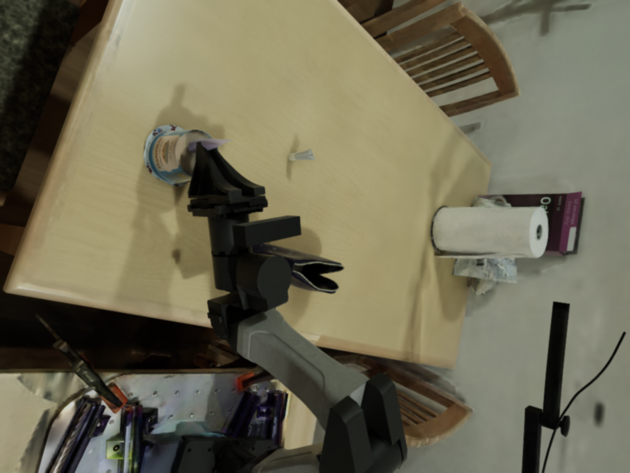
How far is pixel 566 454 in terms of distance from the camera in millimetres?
1209

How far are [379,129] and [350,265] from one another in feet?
1.169

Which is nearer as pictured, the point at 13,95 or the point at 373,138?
the point at 13,95

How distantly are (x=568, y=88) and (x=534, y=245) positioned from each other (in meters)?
0.698

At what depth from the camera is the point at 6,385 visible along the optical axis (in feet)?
1.900

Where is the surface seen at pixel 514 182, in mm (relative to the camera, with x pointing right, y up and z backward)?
(704, 190, -1515)

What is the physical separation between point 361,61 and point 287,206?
1.386 feet

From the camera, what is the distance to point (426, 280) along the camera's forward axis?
1298 mm

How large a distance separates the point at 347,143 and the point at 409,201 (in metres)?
0.298

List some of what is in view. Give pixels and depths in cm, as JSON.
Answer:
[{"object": "chair", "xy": [456, 17], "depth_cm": 118.1}, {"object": "paper towel roll", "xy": [491, 229], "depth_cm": 116.5}]

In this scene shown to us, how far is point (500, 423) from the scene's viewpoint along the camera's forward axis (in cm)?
134.5

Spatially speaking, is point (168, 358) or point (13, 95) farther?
point (168, 358)

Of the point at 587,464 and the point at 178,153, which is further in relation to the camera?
the point at 587,464

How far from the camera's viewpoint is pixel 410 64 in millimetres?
1441

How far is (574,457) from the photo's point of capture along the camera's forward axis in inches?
47.07

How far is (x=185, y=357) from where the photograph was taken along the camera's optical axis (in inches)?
47.55

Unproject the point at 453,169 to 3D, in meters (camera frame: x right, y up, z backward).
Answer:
(0.443, 0.216, -1.378)

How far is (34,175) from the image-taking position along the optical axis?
122.6 cm
